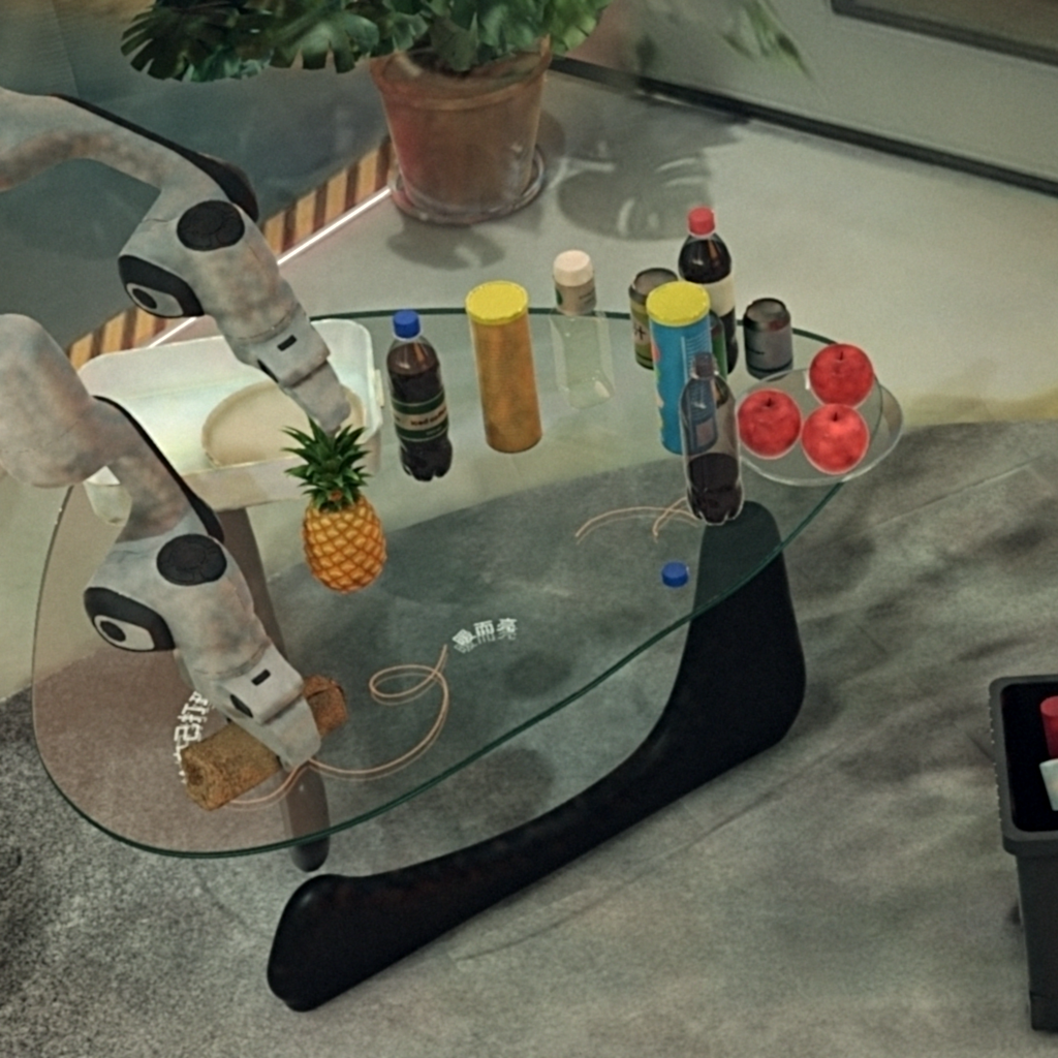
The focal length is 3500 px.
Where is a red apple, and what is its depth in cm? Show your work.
Position in the image: (840, 373)
Endpoints: (809, 371), (873, 378)
Span in the image = sqrt((873 - 809)^2 + (378 - 371)^2) = 64 px
True span ≈ 7.5 cm
Depth = focal length * true span / span in the image = 3500 * 7.5 / 64 = 410.2 cm
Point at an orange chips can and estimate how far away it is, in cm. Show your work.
Position in the image: (493, 356)
Endpoints: (493, 282), (518, 452)
Span in the image = sqrt((518 - 493)^2 + (452 - 282)^2) = 172 px
True span ≈ 21.0 cm
Depth = focal length * true span / span in the image = 3500 * 21.0 / 172 = 427.3 cm
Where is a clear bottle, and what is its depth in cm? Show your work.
Position in the image: (721, 439)
Endpoints: (681, 440), (738, 435)
Span in the image = sqrt((738 - 681)^2 + (440 - 435)^2) = 57 px
True span ≈ 6.3 cm
Depth = focal length * true span / span in the image = 3500 * 6.3 / 57 = 386.8 cm
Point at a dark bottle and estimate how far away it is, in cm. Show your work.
Position in the image: (405, 394)
Endpoints: (389, 400), (445, 391)
Span in the image = sqrt((445 - 389)^2 + (400 - 391)^2) = 57 px
True span ≈ 6.4 cm
Depth = focal length * true span / span in the image = 3500 * 6.4 / 57 = 393.0 cm
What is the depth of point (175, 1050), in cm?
395.2
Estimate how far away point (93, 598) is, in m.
3.58
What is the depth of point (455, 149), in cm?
506.2
